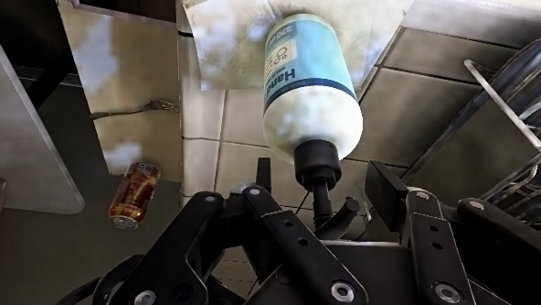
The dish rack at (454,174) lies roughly 0.178 m from the fingertips.
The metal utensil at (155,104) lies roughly 0.371 m from the fingertips.
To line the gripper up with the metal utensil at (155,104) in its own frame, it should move 0.217 m left and 0.028 m down.
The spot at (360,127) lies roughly 0.040 m from the fingertips.
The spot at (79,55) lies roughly 0.405 m from the fingertips.
